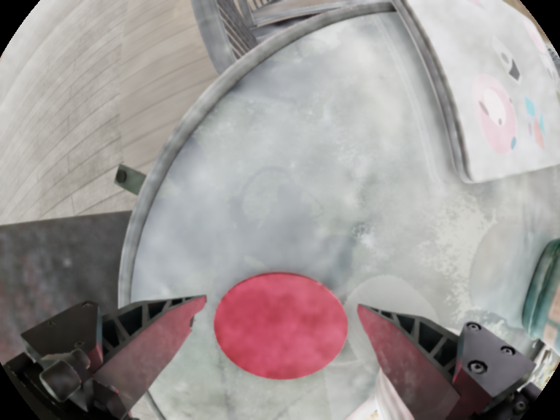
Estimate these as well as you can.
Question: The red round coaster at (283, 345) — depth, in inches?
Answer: 5.0

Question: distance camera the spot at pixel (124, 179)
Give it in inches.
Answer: 28.9

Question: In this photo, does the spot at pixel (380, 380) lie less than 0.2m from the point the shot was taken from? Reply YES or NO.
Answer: YES.

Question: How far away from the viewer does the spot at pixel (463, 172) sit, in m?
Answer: 0.102

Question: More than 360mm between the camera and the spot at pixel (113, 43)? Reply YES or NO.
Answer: YES.

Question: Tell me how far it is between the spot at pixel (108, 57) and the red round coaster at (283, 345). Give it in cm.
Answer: 169.5

